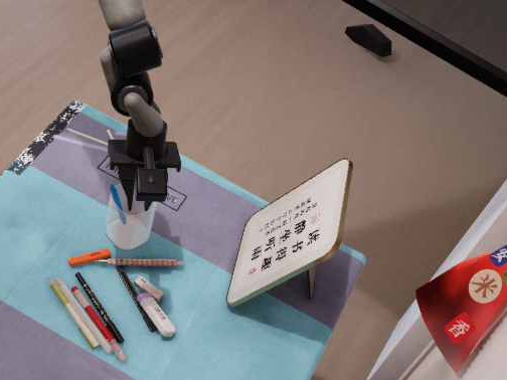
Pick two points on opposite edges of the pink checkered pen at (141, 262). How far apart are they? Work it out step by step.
Physical size: about 15.0 cm
Edges: (93, 261), (184, 263)
Apparent size = sqrt((184 - 93)^2 + (263 - 261)^2) = 91 px
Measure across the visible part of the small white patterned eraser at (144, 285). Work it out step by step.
Physical size: about 5.3 cm
Edges: (135, 279), (161, 298)
Apparent size = sqrt((161 - 135)^2 + (298 - 279)^2) = 32 px
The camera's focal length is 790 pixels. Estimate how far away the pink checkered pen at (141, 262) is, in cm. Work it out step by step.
Depth = focal length * physical size / apparent size = 790 * 15.0 / 91 = 130.2 cm
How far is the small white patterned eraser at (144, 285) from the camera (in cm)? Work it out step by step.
Depth = focal length * physical size / apparent size = 790 * 5.3 / 32 = 130.8 cm
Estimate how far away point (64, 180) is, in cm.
139.9
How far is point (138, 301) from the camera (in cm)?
125.0
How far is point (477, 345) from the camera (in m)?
1.13
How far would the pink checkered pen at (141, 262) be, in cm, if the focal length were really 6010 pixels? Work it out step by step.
Depth = focal length * physical size / apparent size = 6010 * 15.0 / 91 = 990.7 cm
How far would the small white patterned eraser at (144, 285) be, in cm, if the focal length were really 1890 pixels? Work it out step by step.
Depth = focal length * physical size / apparent size = 1890 * 5.3 / 32 = 313.0 cm
